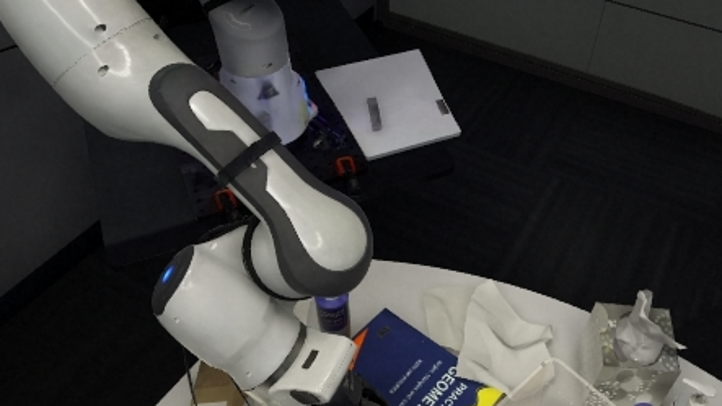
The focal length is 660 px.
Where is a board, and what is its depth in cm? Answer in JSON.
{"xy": [380, 97], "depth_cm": 132.2}
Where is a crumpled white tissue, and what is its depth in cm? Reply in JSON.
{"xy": [514, 356], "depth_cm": 106.9}
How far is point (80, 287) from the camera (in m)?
2.007
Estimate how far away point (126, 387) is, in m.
1.789
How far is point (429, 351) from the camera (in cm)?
104.4
